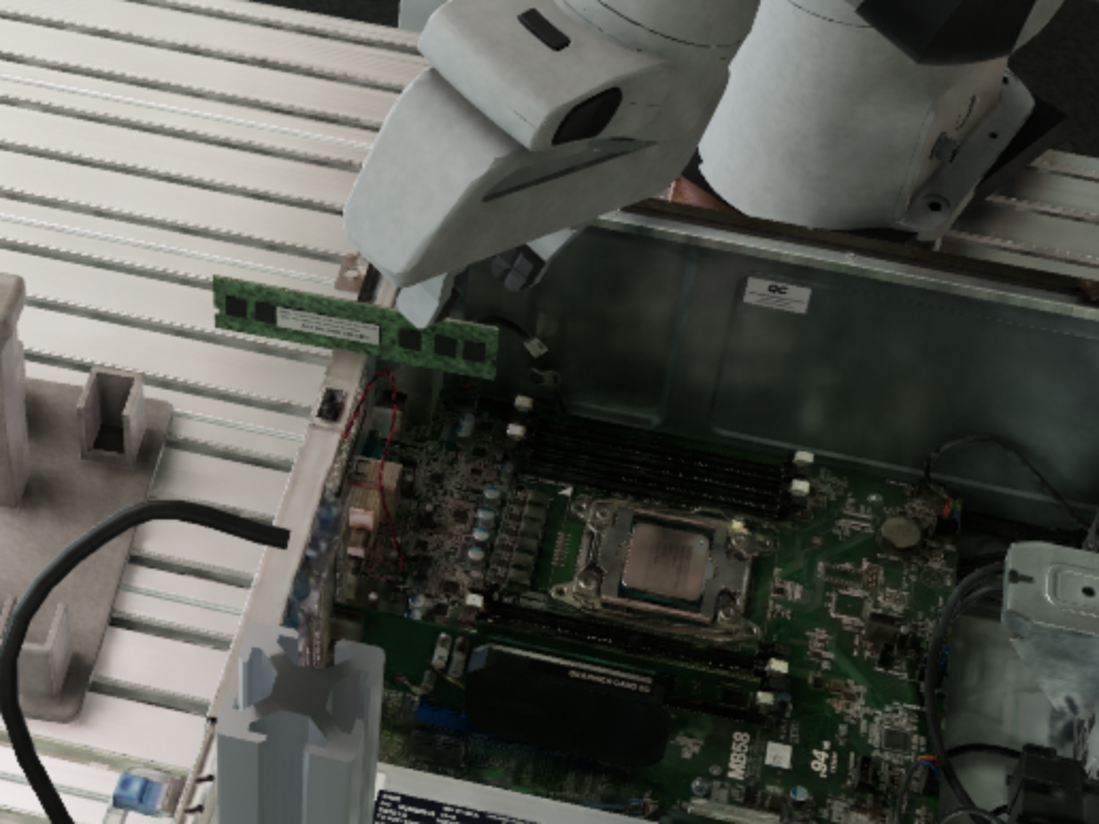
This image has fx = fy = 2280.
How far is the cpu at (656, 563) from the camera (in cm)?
111.7
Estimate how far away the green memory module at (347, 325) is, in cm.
102.5
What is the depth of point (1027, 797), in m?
0.969
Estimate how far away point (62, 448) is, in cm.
118.8
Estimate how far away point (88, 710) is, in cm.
108.5
